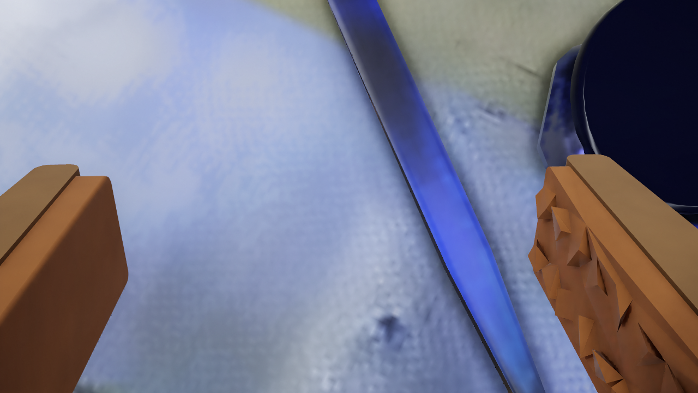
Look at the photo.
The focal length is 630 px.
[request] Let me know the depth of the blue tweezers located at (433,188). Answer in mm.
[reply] Maybe 125 mm.
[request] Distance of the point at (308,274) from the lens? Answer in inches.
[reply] That's 5.1 in.
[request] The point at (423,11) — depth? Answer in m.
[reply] Approximately 0.137 m.
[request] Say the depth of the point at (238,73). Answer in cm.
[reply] Somewhere near 13.4 cm.
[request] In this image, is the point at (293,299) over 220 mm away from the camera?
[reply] No.
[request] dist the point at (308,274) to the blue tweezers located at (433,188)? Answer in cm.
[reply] Close to 3.1 cm.
